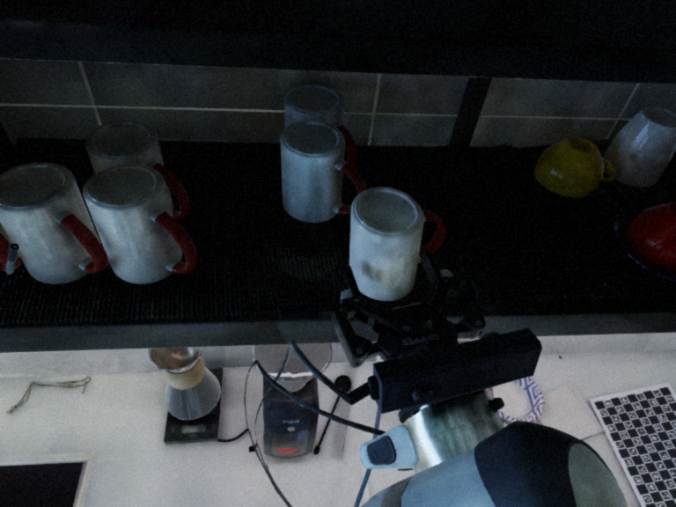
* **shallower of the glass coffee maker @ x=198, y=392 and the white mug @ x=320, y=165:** the white mug
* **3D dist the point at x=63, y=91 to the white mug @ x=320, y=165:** 39.0 cm
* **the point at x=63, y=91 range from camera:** 66.8 cm
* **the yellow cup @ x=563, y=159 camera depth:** 70.5 cm
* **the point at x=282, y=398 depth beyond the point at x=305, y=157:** 37.3 cm
